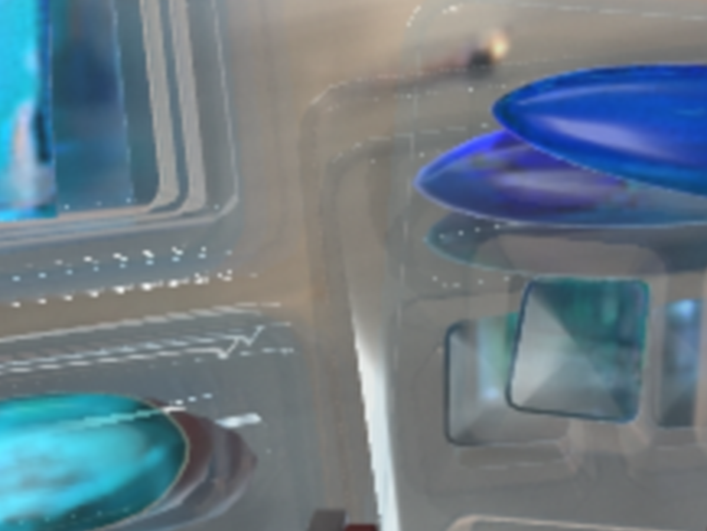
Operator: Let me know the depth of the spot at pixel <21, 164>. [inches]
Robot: about 8.0 inches
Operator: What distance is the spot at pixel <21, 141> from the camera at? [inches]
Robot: about 8.0 inches
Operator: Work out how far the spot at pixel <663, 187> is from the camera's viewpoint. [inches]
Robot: about 7.4 inches
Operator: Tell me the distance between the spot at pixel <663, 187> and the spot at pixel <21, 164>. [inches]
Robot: about 3.1 inches
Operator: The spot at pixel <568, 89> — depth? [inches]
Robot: about 7.4 inches
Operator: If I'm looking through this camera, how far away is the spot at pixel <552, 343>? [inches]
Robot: about 7.7 inches
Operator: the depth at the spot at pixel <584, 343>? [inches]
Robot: about 7.7 inches
